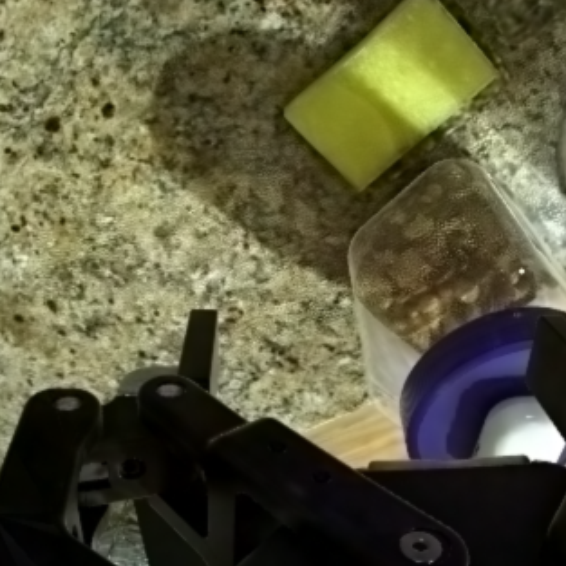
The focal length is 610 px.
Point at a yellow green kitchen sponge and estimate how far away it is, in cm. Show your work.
Pixel: (357, 102)
Endpoints: (351, 48), (429, 133)
Size in pixels = sqrt((429 - 351)**2 + (133 - 48)**2) = 115 px
True size ~ 7.0 cm
Depth = focal length * true size / size in pixels = 610 * 7.0 / 115 = 37.1 cm
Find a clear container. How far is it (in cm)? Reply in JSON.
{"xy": [411, 257], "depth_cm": 33.4}
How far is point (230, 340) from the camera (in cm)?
47.7
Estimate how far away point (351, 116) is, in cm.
35.6
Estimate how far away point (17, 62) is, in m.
0.368
